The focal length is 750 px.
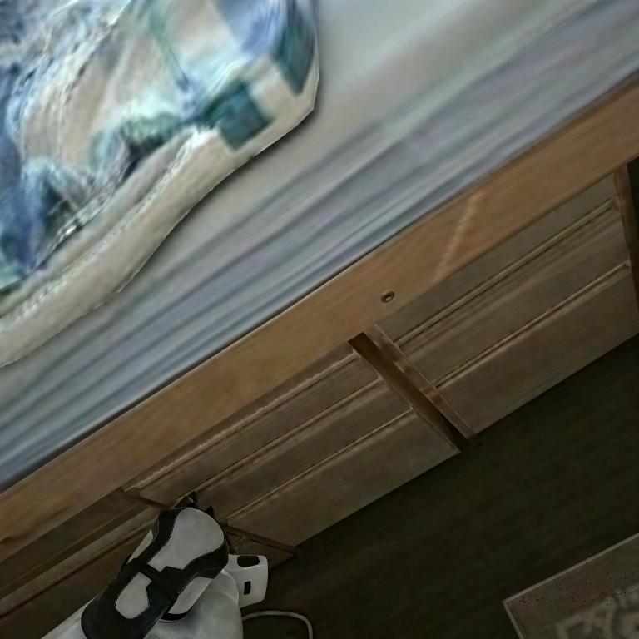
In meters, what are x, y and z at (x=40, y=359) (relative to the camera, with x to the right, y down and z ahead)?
(-0.249, 0.036, 0.673)

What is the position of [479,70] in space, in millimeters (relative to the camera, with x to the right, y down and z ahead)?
(130, -202, 611)

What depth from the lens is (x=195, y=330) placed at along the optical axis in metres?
0.703

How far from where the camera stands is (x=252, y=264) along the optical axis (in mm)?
671

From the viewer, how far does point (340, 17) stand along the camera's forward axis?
2.115 feet

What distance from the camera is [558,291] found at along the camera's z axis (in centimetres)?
118.6

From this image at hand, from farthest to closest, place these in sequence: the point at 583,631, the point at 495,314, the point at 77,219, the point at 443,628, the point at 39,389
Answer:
the point at 443,628 → the point at 583,631 → the point at 495,314 → the point at 39,389 → the point at 77,219

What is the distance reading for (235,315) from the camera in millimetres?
706

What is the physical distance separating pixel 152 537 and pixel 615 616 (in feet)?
2.833

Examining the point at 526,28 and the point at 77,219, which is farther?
the point at 77,219

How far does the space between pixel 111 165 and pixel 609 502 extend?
1134 mm

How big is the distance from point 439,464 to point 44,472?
0.958 m

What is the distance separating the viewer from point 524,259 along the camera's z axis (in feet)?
3.607

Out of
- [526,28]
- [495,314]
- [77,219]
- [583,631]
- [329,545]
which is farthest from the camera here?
[329,545]

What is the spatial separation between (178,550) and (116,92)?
0.496 meters

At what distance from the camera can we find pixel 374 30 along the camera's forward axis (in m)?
0.627

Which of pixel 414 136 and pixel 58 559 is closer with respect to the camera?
pixel 414 136

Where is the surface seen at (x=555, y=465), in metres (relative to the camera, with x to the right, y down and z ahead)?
(0.457, 0.283, 1.462)

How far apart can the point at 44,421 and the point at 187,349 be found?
157 mm

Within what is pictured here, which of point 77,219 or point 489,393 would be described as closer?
point 77,219

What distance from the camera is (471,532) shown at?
1477 mm

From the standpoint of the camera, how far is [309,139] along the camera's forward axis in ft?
2.033

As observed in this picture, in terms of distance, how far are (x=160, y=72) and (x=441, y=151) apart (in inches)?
10.16
